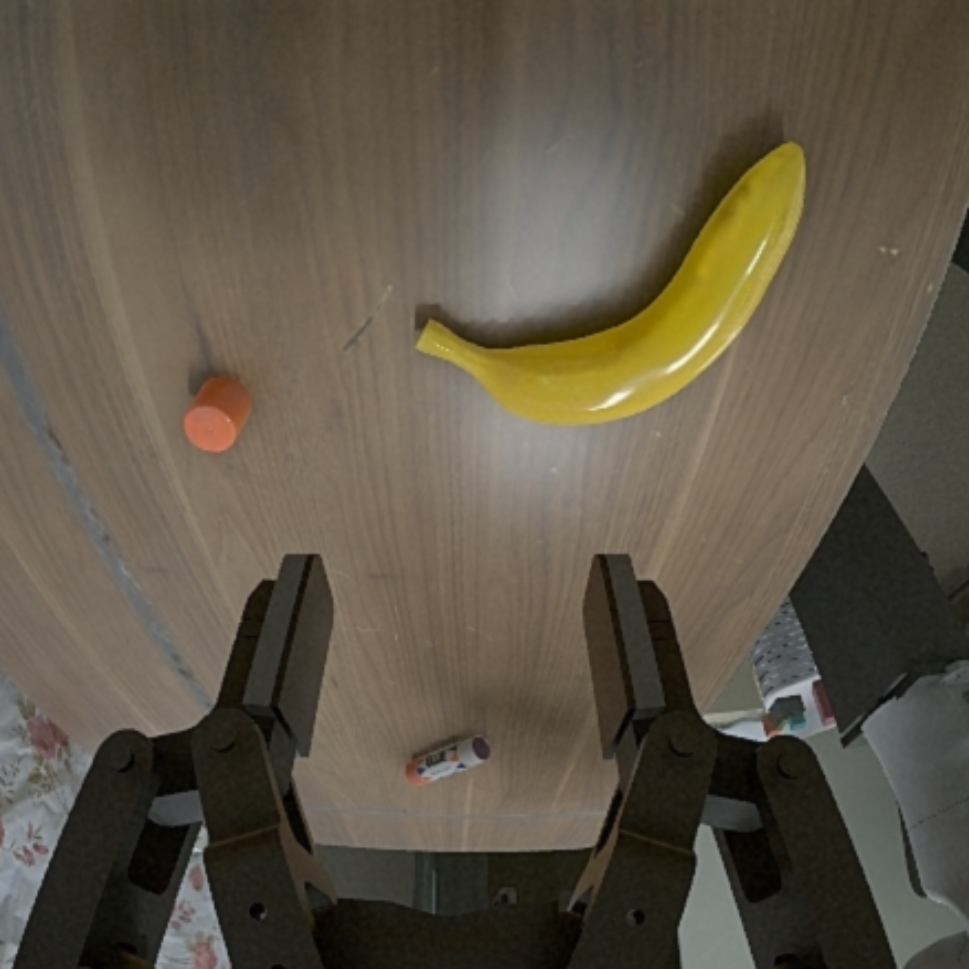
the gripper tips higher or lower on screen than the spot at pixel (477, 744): higher
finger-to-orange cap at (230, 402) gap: 17.4 cm
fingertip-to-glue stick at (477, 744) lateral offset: 0.7 cm to the right
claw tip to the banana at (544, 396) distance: 12.7 cm
